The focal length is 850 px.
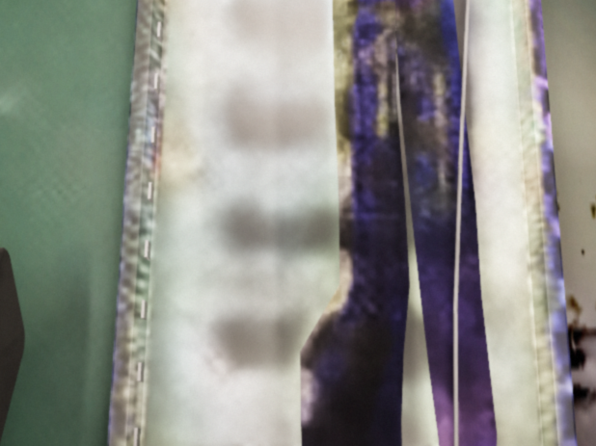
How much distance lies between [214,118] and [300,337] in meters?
0.043

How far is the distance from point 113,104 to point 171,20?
1.9cm

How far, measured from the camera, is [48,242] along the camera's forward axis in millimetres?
154

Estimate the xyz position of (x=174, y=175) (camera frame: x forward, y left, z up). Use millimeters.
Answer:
(153, 22, 8)

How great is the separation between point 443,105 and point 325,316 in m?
0.045

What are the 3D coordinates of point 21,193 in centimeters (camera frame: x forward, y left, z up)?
(15.7, 5.0, 0.5)

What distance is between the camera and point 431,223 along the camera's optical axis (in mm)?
149

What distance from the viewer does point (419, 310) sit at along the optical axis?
14.5 centimetres

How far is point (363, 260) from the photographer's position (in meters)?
0.147

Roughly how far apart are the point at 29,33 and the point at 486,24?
88mm

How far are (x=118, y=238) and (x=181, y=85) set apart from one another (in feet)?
0.100

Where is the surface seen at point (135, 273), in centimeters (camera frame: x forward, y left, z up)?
(14.5, 2.7, -0.8)

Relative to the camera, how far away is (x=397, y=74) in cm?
15.8

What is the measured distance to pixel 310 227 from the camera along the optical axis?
150 millimetres

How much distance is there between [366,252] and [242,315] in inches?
0.94

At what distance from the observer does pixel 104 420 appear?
0.145 m

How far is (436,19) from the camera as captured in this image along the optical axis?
6.33 inches

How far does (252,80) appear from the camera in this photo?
6.23 inches
